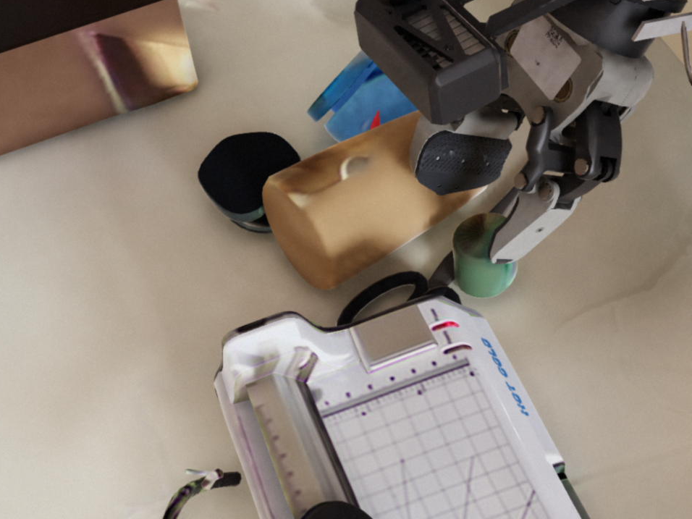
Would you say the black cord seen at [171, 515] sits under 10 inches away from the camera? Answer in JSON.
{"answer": false}

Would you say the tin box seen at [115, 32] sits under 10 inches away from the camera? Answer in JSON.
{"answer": false}

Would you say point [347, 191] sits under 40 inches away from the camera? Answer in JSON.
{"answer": true}

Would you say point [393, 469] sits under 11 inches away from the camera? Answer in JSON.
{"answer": false}

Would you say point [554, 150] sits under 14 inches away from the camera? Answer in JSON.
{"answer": false}

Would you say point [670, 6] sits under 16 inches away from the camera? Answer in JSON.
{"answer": false}

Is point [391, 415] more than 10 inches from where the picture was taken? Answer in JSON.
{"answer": true}

